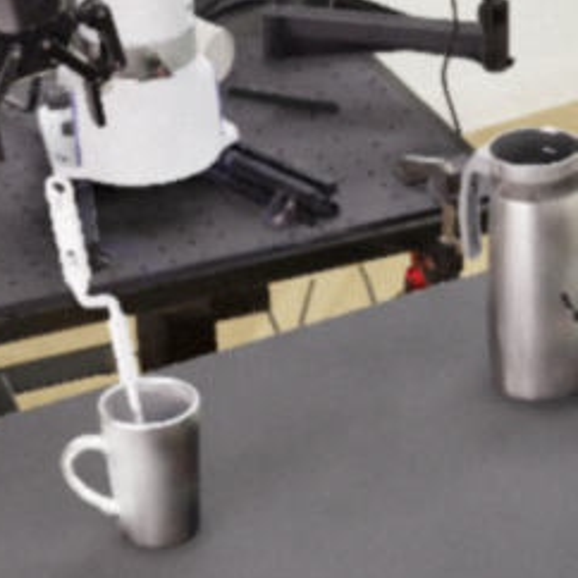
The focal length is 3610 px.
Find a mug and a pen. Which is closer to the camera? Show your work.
Mug: at (142, 459), depth ≈ 299.9 cm
Pen: at (330, 108), depth ≈ 366.7 cm
Compare the depths: 299.9 < 366.7
Answer: mug
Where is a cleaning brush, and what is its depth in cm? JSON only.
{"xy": [63, 225], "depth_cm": 293.8}
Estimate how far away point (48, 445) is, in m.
3.222
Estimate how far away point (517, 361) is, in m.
3.187
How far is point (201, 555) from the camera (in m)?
3.031
